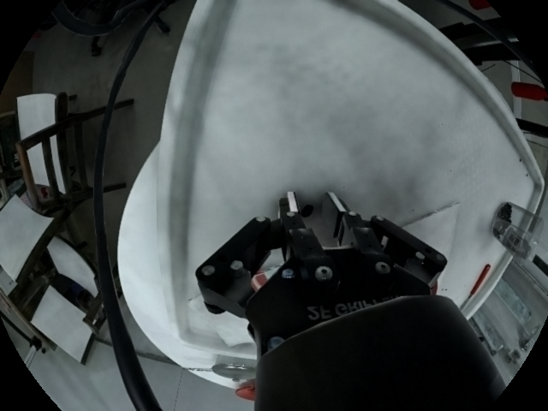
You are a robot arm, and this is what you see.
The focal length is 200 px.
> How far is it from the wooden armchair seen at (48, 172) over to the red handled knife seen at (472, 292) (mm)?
Roughly 1199 mm in a straight line.
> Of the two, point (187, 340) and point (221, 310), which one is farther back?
Point (187, 340) lies farther out.
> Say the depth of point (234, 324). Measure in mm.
Roughly 221 mm.
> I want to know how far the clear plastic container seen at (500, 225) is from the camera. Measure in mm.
The camera is 154 mm from the clear plastic container seen at (500, 225).
